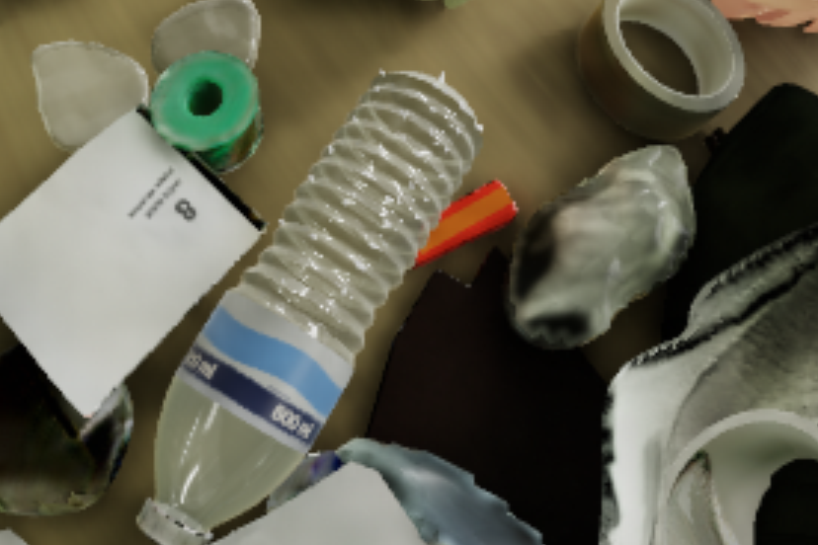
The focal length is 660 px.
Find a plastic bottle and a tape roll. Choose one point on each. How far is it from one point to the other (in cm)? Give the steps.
Plastic bottle: pixel (253, 339), depth ≈ 22.8 cm
Tape roll: pixel (665, 7), depth ≈ 38.3 cm
Offset in the image plane ≈ 26.7 cm
Depth offset = 38.3 - 22.8 = 15.5 cm
Total distance = √(offset in the image plane² + depth offset²) = √(26.7² + 15.5²) = 30.9 cm
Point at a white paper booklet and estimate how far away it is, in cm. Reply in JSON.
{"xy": [143, 202], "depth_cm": 26.6}
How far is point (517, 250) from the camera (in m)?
0.306
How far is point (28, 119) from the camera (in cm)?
29.2
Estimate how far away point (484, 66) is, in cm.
36.2
